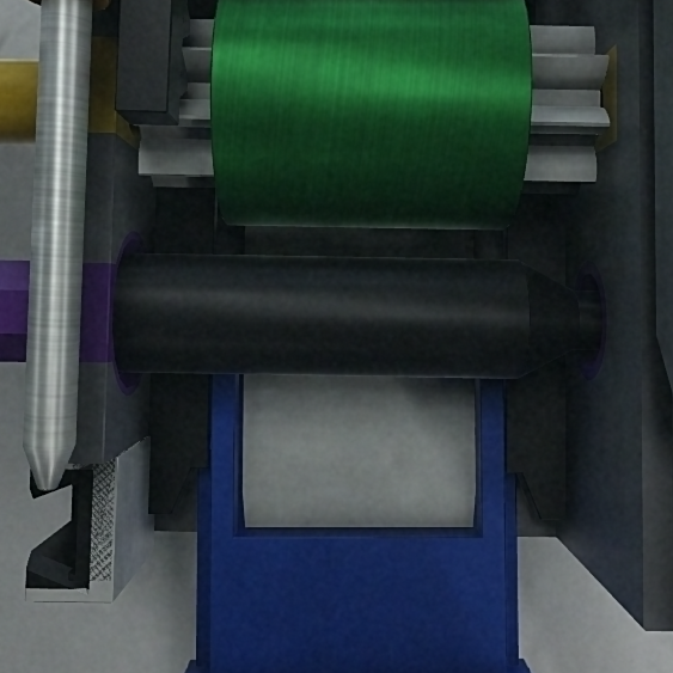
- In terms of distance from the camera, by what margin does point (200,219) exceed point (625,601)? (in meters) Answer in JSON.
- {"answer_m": 0.038}
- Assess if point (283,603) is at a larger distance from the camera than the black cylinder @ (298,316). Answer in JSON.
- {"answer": true}
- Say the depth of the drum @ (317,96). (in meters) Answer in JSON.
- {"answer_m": 0.143}
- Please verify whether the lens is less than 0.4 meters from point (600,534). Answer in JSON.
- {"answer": true}
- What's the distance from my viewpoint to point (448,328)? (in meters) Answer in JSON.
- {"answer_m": 0.159}
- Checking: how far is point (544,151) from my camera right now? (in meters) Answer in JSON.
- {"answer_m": 0.160}
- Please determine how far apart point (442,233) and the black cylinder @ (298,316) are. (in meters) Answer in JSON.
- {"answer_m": 0.048}
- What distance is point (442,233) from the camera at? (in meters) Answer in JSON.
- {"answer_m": 0.190}
